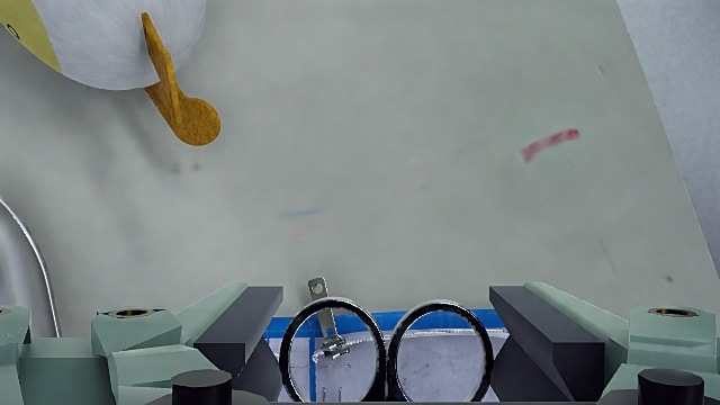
Is the gripper lined up with pixel x=141, y=52 to within 0.05 meters? Return a boolean.
false
Suppose you drive the end effector forward by 0.062 meters. Would you still come up short of pixel x=359, y=332? Return a boolean.
true
Please estimate the fingertips' distance from pixel x=372, y=92.
Distance is 0.107 meters.
Camera distance of pixel x=141, y=52?
It's about 0.184 meters away.
For alignment with pixel x=359, y=332, what lateral step should the arm take?
0.006 meters to the left or so.
